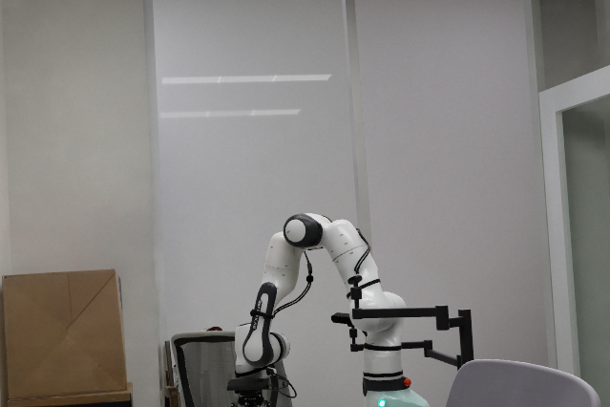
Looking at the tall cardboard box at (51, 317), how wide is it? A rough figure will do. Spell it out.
Fifty-two centimetres.

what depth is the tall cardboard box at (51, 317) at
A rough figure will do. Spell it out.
Three hundred thirty-nine centimetres.

